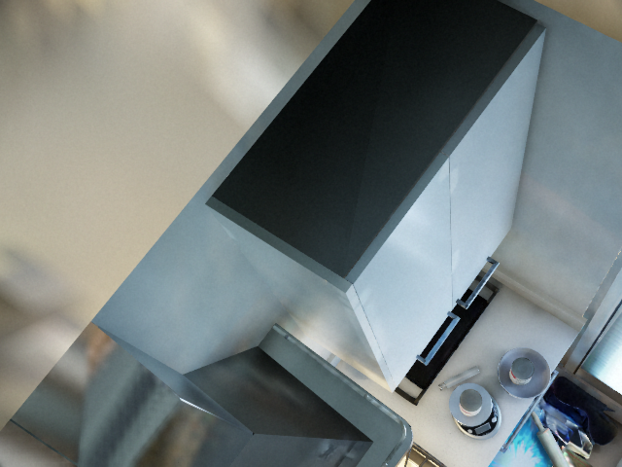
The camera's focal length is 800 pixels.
<question>Depth comparison between the cabinet door near <485, 175> and the spot at pixel <427, 341>: which is farther?</question>
<answer>spot at pixel <427, 341></answer>
<question>What's nearer the camera in this picture, the spot at pixel <397, 437> or the spot at pixel <144, 449>?</question>
<answer>spot at pixel <144, 449></answer>
<question>Depth reading at the spot at pixel <566, 164>? (in cm) Round it.</question>
<answer>191</answer>
<question>How far into the scene is the spot at pixel <546, 319>, counting from the camera? (in cm) Round it.</question>
<answer>288</answer>
